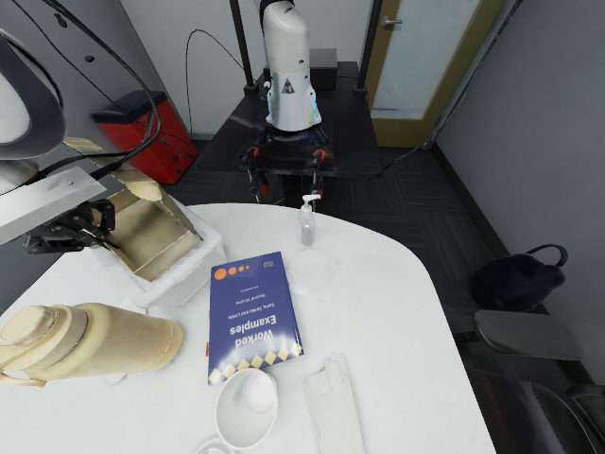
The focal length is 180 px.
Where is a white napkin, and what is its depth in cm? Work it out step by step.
Pixel: (311, 280)
Opposite edges: (301, 294), (318, 251)
Size in the image = √((318 − 301)² + (294 − 251)²) = 46 px
Physical size ≈ 13.1 cm
Depth = focal length × physical size ÷ size in the image = 180 × 13.1 ÷ 46 = 51.3 cm
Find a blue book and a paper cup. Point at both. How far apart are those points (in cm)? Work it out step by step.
Blue book: at (237, 317), depth ≈ 39.1 cm
Paper cup: at (250, 392), depth ≈ 34.6 cm
Difference in the image plane ≈ 13.1 cm
Depth difference = 39.1 − 34.6 = 4.5 cm
Straight-line distance = √(difference in the image plane² + depth difference²) = √(13.1² + 4.5²) = 13.9 cm
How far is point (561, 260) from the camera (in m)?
0.775
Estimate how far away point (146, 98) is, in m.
1.487
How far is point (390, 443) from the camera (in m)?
0.312
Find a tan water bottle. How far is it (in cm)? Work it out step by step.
Pixel: (128, 340)
Opposite edges: (99, 302), (106, 374)
Size in the image = √((106 − 99)² + (374 − 302)²) = 72 px
Physical size ≈ 11.1 cm
Depth = focal length × physical size ÷ size in the image = 180 × 11.1 ÷ 72 = 27.8 cm
